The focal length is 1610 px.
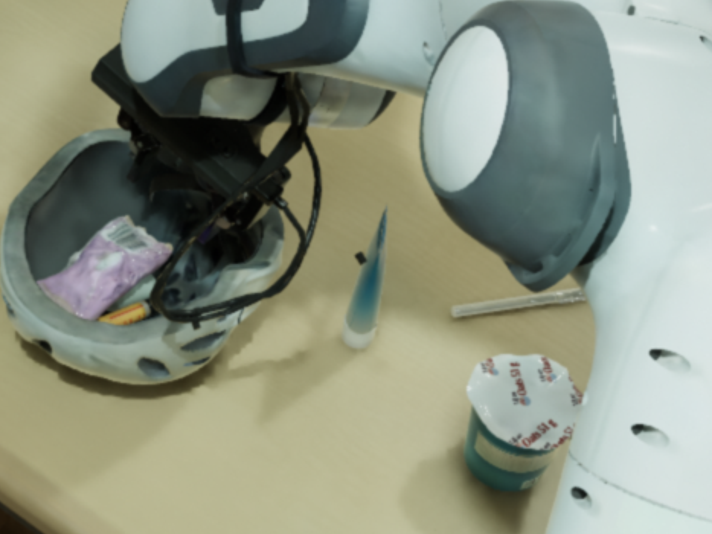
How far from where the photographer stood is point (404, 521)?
130.5cm

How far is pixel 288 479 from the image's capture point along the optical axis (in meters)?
1.31

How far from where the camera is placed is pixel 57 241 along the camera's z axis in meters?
1.38

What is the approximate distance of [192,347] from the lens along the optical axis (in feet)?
4.20

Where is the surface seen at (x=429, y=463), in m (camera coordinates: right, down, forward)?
(0.061, 0.164, 1.347)

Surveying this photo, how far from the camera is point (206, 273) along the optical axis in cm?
140.2

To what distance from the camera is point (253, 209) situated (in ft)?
4.00

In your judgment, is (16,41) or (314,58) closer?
(314,58)

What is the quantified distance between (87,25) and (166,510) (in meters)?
0.59

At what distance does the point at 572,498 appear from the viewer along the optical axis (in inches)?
24.72

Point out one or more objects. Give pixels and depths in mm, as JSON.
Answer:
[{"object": "purple plastic wrapper", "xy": [125, 263], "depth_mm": 1336}, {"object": "blue tube", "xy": [366, 287], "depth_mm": 1344}]

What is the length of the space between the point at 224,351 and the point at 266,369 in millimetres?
40

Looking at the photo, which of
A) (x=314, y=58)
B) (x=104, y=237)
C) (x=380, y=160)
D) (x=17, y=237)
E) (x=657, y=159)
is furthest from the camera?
(x=380, y=160)

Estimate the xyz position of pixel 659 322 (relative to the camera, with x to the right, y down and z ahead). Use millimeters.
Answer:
(114, 21, 602)

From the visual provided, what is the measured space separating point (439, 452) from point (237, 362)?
0.19 meters

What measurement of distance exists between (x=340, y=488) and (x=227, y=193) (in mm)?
329

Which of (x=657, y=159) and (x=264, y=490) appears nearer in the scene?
(x=657, y=159)

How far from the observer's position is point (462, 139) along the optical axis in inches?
25.06
